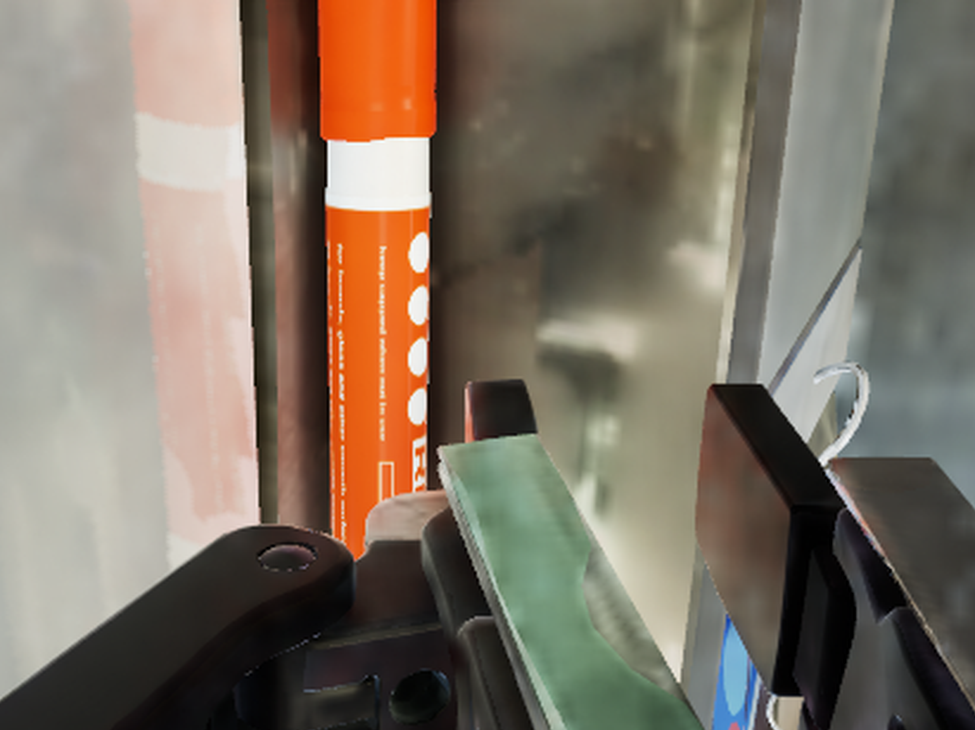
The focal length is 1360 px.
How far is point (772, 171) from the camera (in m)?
0.188
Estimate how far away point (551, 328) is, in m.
0.216
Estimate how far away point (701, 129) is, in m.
0.195
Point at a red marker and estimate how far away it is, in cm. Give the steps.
Position in the image: (373, 297)
Endpoints: (330, 348), (426, 348)
Size in the image = 426 - 330 = 96 px
True size: about 1.6 cm
Depth = focal length * true size / size in the image = 1360 * 1.6 / 96 = 22.7 cm
